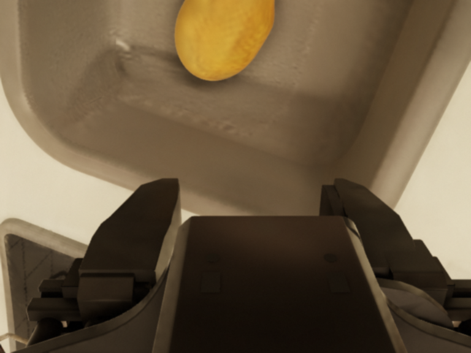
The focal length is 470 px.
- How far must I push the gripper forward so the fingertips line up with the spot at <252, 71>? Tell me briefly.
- 0.124 m more.
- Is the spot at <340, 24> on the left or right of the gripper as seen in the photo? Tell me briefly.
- Pretty sure it's right.
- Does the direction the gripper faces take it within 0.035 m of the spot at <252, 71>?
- yes
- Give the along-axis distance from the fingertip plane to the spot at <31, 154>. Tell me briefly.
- 0.091 m or so.
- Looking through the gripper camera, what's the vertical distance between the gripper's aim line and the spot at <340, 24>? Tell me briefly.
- It's 0.041 m up.
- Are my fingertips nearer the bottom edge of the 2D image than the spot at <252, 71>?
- Yes.
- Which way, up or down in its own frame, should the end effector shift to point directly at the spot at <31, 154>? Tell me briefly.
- Move the gripper down.
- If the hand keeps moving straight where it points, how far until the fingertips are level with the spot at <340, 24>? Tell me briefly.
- 0.109 m or so.
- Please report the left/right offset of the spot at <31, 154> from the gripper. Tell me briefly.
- 0.107 m to the left, more or less.
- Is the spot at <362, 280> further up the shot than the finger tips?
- No.
